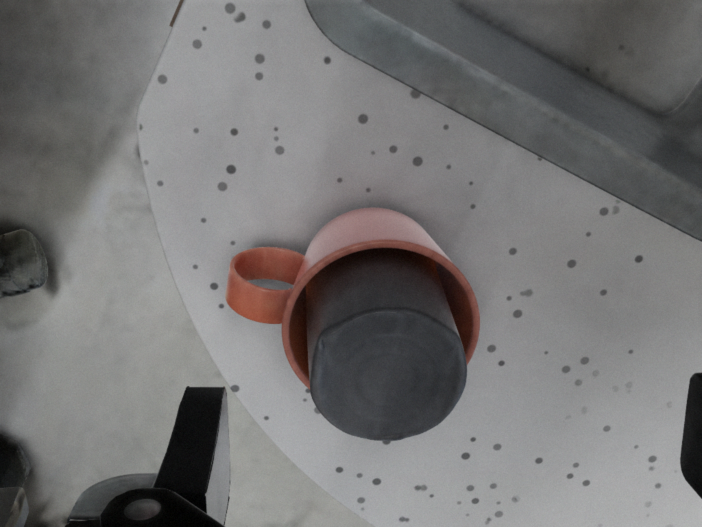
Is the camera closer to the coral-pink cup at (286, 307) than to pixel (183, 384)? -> Yes
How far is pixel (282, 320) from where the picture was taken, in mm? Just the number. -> 246
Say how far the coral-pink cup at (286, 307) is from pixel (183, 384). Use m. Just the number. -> 0.753
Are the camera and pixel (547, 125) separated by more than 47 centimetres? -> No
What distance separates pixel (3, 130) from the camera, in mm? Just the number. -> 820
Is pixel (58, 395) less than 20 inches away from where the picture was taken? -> No
